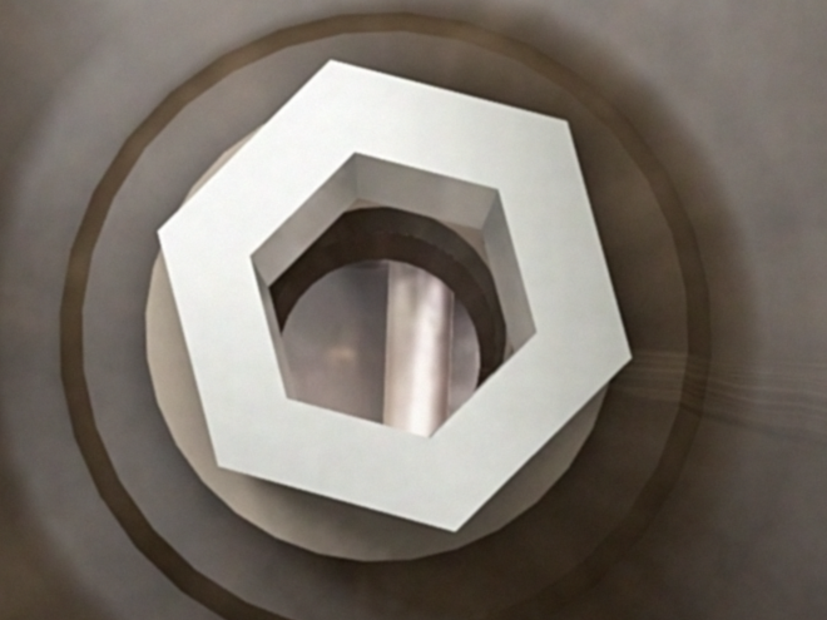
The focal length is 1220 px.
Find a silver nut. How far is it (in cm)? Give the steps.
Location: (248, 386)
Edges: (220, 466), (567, 123)
Size in the image = √((567 - 220)² + (466 - 123)²) = 488 px
Real size ≈ 2.5 cm
Distance from the camera = focal length × real size / size in the image = 1220 × 2.5 / 488 = 6.2 cm
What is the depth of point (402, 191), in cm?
6.8
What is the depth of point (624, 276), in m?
0.08
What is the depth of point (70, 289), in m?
0.08
